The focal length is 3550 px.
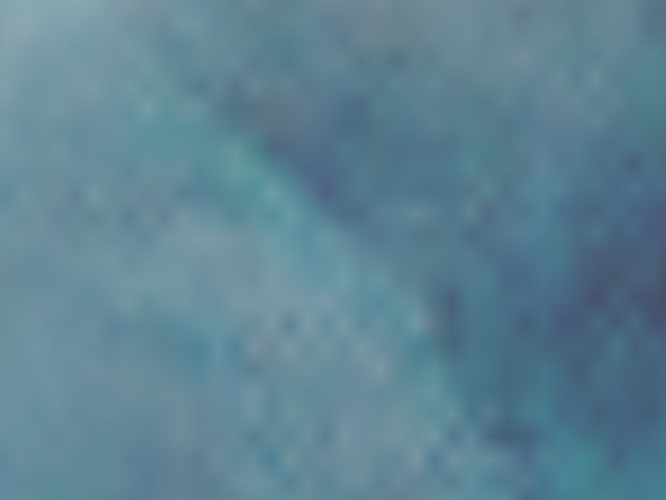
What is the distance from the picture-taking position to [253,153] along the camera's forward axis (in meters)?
0.26

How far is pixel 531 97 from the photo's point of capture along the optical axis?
25.3cm

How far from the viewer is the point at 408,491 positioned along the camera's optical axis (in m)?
0.25

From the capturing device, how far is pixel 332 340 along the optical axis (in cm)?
25.5

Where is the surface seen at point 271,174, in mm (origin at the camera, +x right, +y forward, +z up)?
(-4, 257, 5)

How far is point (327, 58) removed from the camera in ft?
0.84

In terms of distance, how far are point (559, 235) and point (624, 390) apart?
1.2cm

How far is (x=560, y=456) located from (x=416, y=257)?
0.058 ft

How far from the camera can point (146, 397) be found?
25.7 centimetres

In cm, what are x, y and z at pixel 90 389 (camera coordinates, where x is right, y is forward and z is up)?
(-1.8, 25.8, -1.0)

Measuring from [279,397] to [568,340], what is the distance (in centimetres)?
2.1

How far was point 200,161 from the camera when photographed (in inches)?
10.16

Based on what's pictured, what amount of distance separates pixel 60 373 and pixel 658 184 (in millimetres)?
46

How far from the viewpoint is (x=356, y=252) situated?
0.26 m

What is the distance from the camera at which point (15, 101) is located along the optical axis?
0.858ft

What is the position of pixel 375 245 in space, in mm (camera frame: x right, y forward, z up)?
(3, 255, 0)
